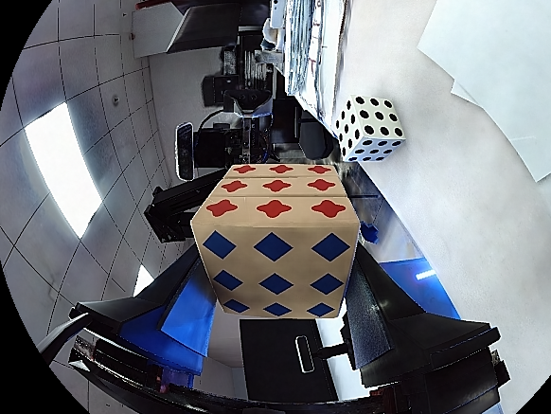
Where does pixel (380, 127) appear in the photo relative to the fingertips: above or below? In the photo, pixel (380, 127) is above the fingertips.
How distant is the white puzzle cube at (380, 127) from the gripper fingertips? I estimate 16.1 cm.
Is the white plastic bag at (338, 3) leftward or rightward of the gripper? The answer is right.
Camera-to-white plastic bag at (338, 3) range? I'd say 28.4 cm.
